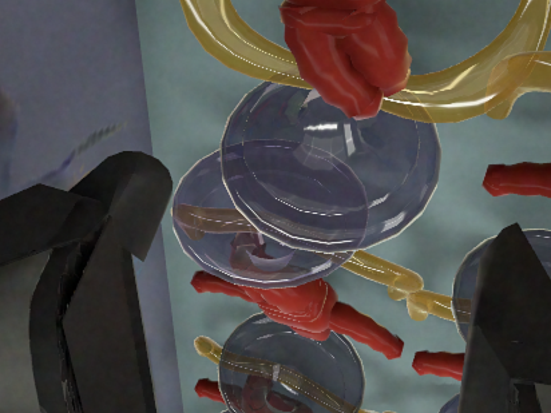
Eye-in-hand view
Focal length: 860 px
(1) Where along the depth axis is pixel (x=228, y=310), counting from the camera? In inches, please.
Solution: 9.6 inches.
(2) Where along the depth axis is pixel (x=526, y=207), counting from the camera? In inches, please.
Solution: 6.6 inches.
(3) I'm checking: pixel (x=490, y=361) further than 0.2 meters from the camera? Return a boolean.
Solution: False
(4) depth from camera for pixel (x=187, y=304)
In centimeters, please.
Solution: 25.1 centimeters.
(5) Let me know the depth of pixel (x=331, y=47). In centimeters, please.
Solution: 12.3 centimeters.
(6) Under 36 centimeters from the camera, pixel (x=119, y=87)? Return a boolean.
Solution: True
